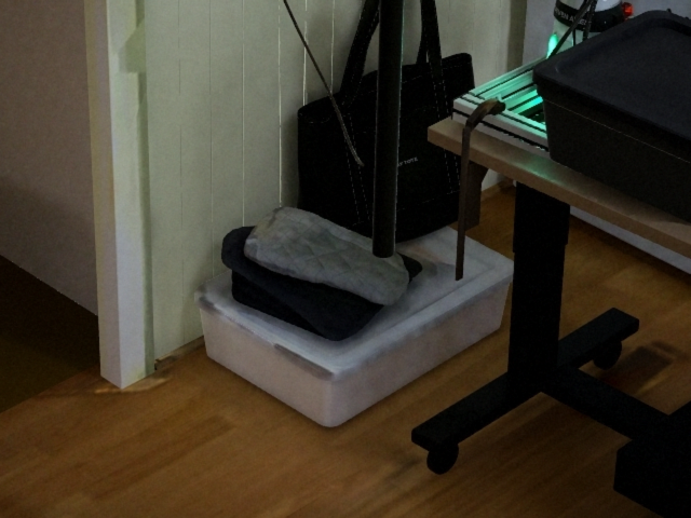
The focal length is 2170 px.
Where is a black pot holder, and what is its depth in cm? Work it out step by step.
Location: (283, 300)
Edge pixels: (221, 248), (357, 332)
Size in the image = sqrt((357 - 221)**2 + (332 - 248)**2) = 160 px
Real size ~ 32.2 cm
Distance from the camera = focal length * real size / size in the image = 2170 * 32.2 / 160 = 436.7 cm
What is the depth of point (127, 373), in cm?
430.4
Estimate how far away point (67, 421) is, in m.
4.219
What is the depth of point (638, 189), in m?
3.479
